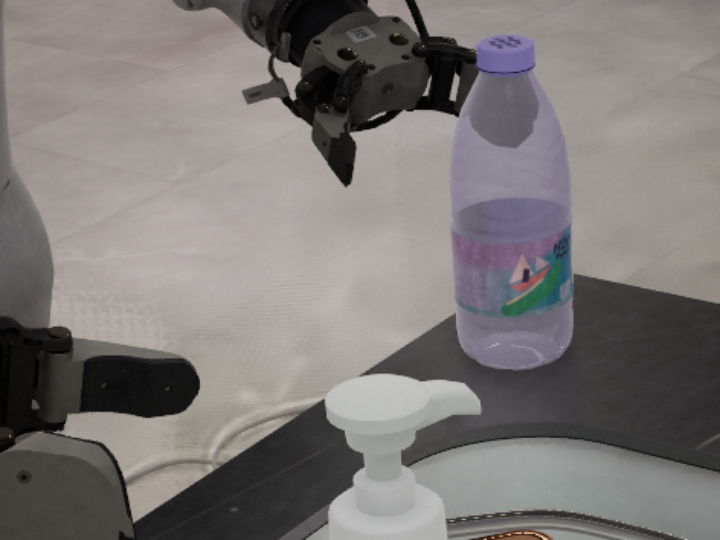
Could you estimate how far the purple water bottle @ column 498, row 144 is from the camera? Round it. 1.5 meters.
Which one is closer to the lens, pixel column 60, row 513 or pixel column 630, row 343, in this image? Pixel column 60, row 513.
Based on this photo, what's the distance between pixel column 365, row 444 and the purple water bottle @ column 498, row 144? Round it. 0.7 meters.
I want to know how far pixel column 48, row 276 is from the camera. Round it. 1.5 meters.
Of the two, pixel column 365, row 444 and pixel column 525, row 45, which is closest to the camera? Pixel column 365, row 444.
Tell me the distance between pixel column 466, row 408 and pixel column 9, row 299. Round it. 0.7 meters.
Now determine: pixel column 466, row 408 or pixel column 9, row 299, which is farther from the camera? Pixel column 9, row 299.
